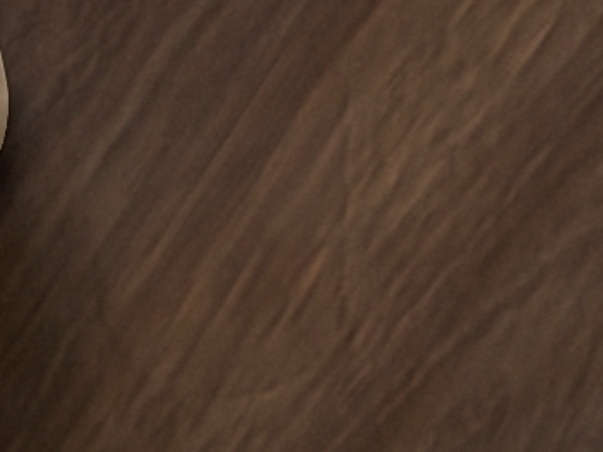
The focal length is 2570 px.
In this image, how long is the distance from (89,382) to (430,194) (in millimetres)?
99

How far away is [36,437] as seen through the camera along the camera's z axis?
0.626 metres

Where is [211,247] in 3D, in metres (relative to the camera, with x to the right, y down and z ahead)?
(-0.023, 0.005, 0.645)

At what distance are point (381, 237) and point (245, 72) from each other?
5.7cm

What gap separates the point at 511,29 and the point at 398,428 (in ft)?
0.369

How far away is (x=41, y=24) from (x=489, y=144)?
11.9 cm

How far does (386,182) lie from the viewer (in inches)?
25.68

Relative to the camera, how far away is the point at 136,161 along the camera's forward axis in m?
0.652

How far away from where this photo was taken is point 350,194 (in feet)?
2.135

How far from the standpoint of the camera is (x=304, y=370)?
63.4cm

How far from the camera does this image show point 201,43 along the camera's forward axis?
0.664 metres

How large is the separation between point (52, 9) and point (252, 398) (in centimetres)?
11.7

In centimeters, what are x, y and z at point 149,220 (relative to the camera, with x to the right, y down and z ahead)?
(-3.8, -0.2, 64.7)

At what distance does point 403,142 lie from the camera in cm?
65.6

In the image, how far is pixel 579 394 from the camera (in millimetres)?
634

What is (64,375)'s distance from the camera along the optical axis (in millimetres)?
632

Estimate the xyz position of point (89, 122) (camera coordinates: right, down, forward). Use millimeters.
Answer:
(-54, -26, 656)
